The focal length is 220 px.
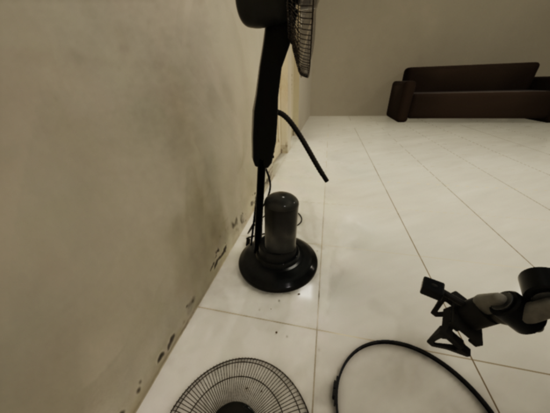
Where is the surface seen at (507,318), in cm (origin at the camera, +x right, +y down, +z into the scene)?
(41.8, 20.0, 39.5)

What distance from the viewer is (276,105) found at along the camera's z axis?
578 millimetres

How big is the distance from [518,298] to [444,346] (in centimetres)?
19.5

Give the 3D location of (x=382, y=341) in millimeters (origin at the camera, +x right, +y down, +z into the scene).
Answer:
(288, 361, 591)

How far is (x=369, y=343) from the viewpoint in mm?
587

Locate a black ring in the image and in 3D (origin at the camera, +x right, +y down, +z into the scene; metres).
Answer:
(472, 390), at (0.449, 0.417, 0.499)

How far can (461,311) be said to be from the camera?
48.5 centimetres

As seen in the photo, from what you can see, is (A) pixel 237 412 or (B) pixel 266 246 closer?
(A) pixel 237 412

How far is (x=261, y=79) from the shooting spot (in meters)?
0.559

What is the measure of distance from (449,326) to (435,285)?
0.275 ft

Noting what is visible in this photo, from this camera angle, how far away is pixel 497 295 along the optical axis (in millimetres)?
413

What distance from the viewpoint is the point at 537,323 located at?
37.7cm

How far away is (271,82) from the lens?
556mm

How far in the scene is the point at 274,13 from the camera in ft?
1.540

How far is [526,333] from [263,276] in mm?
618

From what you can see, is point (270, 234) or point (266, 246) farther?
point (266, 246)

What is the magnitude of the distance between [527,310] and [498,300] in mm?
36

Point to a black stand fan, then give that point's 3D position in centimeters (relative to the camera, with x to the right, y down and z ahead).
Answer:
(274, 18), at (-0.2, -40.9, 47.8)
